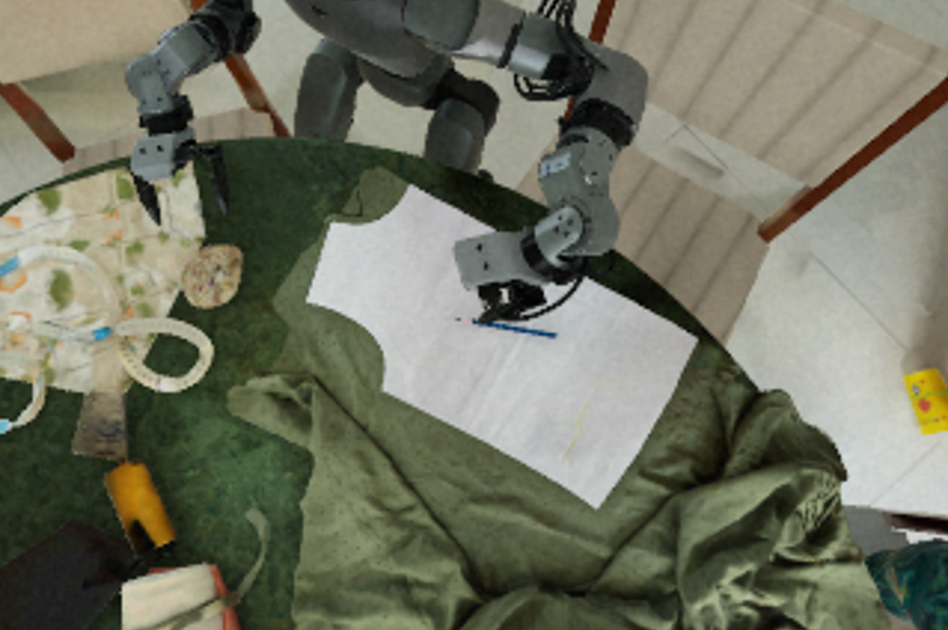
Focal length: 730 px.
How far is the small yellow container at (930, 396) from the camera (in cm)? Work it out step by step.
True span ~ 12.5 cm
Edge pixels: (922, 371), (942, 430)
Span in the image = sqrt((942 - 922)**2 + (430 - 371)**2) = 62 px
Depth = focal length * true span / span in the image = 730 * 12.5 / 62 = 147.2 cm
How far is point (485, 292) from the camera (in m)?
0.71
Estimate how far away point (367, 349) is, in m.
0.96
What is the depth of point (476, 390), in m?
0.93
